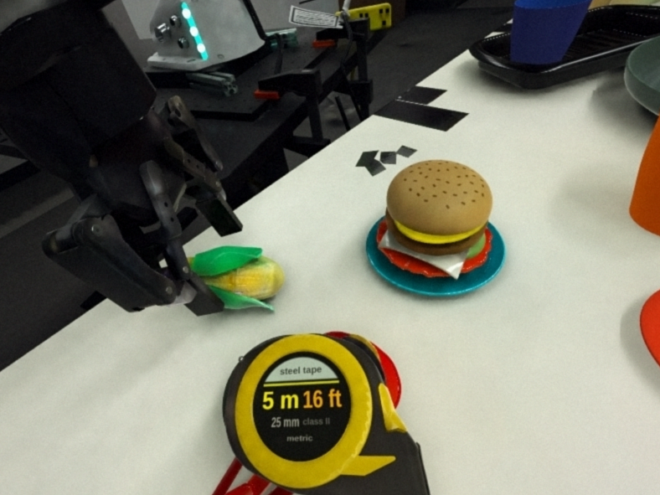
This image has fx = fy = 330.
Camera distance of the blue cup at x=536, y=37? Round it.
42 centimeters
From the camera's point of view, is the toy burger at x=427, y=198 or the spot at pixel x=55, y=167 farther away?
the toy burger at x=427, y=198
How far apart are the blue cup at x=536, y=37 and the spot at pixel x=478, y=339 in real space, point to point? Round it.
40 centimeters
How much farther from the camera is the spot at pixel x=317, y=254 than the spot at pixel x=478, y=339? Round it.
7 centimeters
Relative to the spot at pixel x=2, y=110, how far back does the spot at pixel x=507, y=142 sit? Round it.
25 centimeters
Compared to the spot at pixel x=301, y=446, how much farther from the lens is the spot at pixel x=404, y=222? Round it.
10 centimeters
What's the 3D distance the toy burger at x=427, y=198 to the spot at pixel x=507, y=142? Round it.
21 centimeters
